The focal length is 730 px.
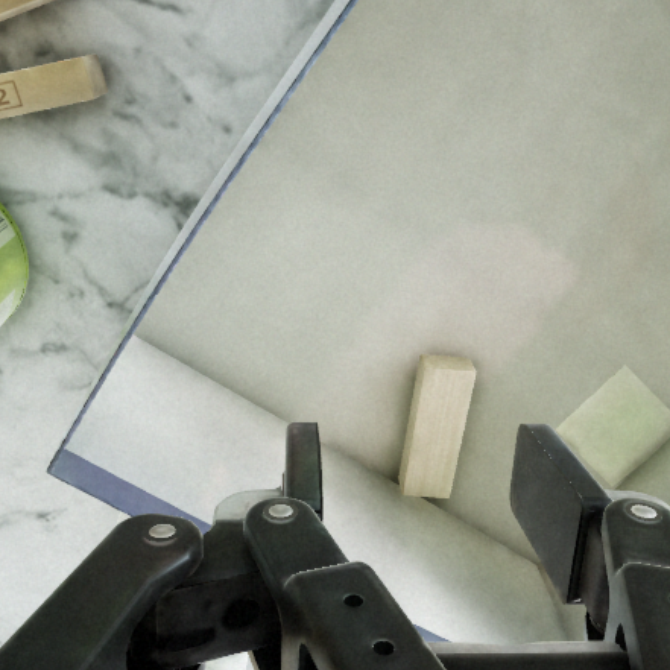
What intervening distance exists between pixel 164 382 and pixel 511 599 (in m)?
0.201

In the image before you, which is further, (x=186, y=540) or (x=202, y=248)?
(x=202, y=248)

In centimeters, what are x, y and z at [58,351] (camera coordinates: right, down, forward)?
(-13.4, 0.8, 35.2)

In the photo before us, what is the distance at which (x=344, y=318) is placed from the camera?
0.349 m

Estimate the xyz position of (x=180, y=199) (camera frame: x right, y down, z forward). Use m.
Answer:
(-0.069, -0.060, 0.325)

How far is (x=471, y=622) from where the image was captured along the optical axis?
32.5 centimetres

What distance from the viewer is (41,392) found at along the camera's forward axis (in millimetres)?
360

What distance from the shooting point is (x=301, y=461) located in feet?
0.463

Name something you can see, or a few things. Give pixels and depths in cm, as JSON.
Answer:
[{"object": "wooden block", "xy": [444, 433], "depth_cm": 36.0}]

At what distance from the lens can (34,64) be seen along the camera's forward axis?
300 mm

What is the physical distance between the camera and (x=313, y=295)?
0.344m

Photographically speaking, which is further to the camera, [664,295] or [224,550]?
[664,295]

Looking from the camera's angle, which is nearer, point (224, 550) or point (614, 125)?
point (224, 550)

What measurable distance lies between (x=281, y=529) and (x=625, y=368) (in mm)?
296

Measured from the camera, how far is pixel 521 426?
163 millimetres

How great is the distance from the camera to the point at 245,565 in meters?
0.113

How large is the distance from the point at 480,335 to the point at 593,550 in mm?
232

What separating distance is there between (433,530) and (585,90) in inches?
8.60
